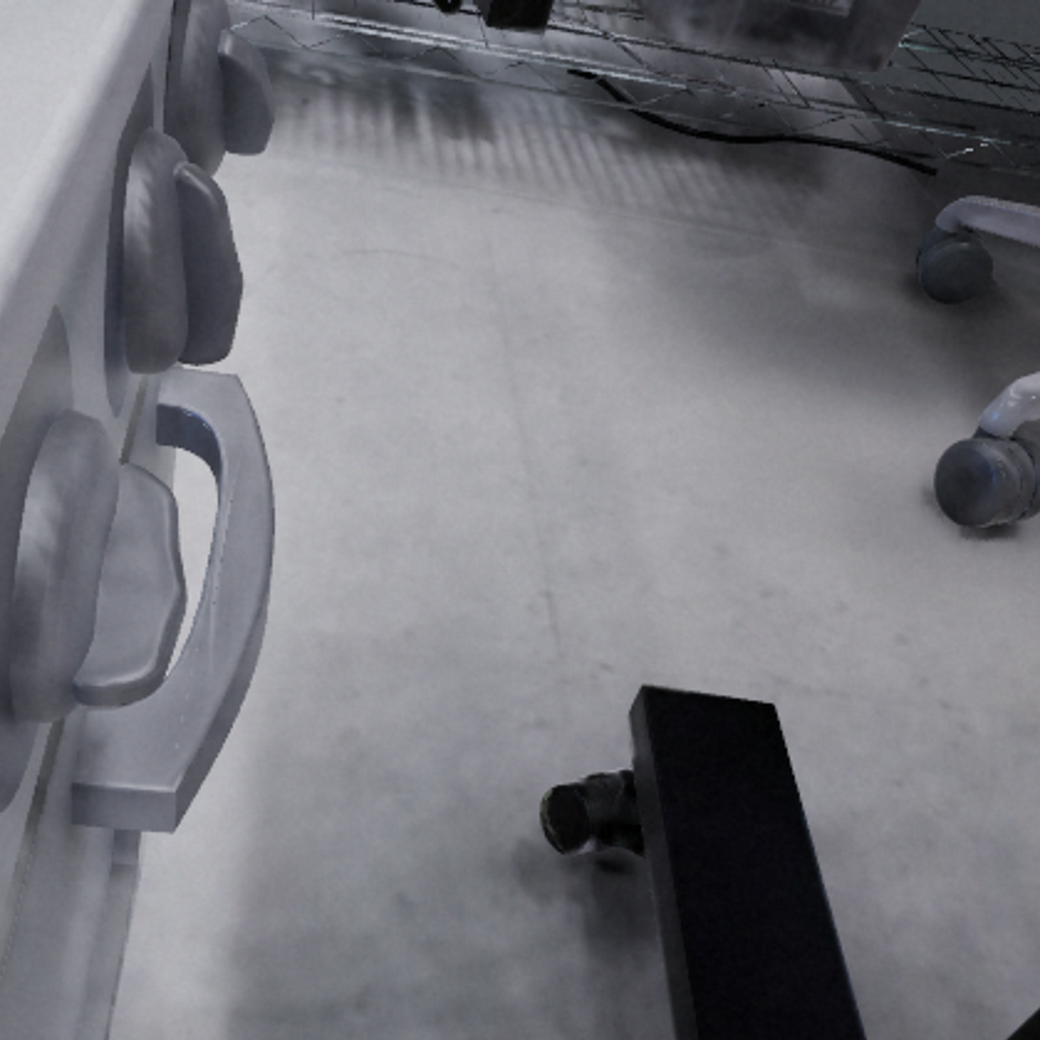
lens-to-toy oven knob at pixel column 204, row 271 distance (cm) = 19.1
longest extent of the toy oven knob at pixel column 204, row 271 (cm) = 3.2
